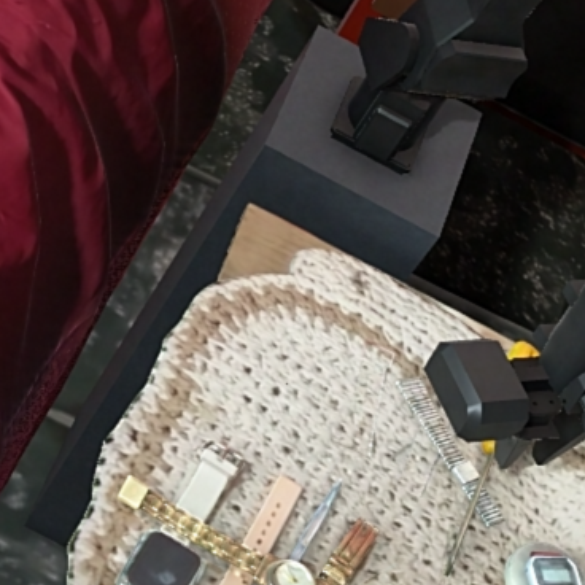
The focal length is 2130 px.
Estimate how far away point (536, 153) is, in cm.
241.9
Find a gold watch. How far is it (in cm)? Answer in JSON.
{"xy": [272, 571], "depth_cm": 127.8}
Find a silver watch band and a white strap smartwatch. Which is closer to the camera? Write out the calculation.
Silver watch band: at (409, 390), depth ~ 141.2 cm
White strap smartwatch: at (142, 582), depth ~ 124.2 cm
Compare the depths: 124.2 < 141.2
Answer: white strap smartwatch
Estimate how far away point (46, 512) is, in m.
1.905
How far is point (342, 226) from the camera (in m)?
1.535
